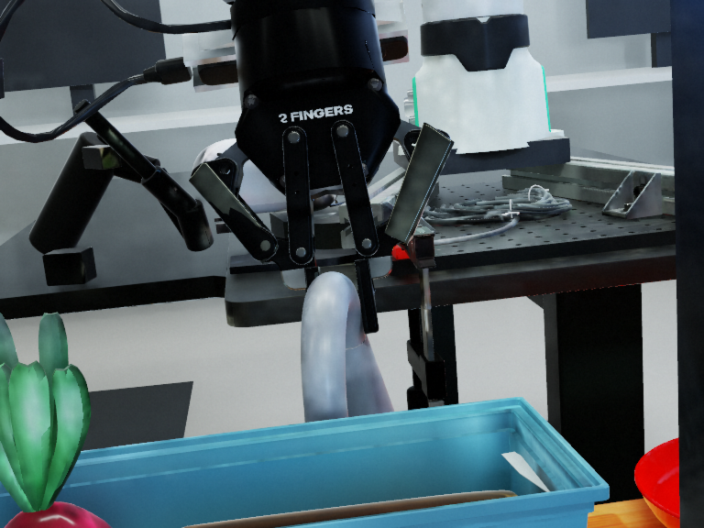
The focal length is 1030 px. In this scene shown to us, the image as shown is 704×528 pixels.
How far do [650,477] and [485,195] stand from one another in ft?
1.755

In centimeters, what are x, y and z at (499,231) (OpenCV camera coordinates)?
(13.4, -3.0, 93.5)

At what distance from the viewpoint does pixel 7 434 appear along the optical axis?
0.345m

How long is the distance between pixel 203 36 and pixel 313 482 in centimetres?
29.0

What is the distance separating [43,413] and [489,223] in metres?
0.697

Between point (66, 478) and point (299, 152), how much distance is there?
0.699 feet

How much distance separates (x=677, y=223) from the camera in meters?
0.452

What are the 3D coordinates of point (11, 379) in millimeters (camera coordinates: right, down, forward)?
(-111, 37, 333)

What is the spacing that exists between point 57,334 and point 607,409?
27.43 inches

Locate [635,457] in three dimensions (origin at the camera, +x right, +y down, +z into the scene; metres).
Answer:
(0.267, 0.182, 0.965)

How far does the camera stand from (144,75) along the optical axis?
60.9cm

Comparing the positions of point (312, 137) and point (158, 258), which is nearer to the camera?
point (312, 137)

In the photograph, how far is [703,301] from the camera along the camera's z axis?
1.428 feet

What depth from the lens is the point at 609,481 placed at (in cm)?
96.7

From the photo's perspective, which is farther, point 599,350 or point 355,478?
point 599,350

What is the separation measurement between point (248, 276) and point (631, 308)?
34.9cm

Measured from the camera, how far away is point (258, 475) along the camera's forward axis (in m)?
0.420

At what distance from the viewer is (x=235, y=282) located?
894mm

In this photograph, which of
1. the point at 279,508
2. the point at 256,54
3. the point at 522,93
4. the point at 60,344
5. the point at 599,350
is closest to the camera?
the point at 60,344

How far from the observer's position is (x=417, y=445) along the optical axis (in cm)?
42.6

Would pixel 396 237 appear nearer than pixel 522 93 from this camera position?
Yes

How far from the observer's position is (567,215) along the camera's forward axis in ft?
3.303

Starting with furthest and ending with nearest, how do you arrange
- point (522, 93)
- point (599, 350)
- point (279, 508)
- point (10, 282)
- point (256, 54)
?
1. point (522, 93)
2. point (10, 282)
3. point (599, 350)
4. point (256, 54)
5. point (279, 508)
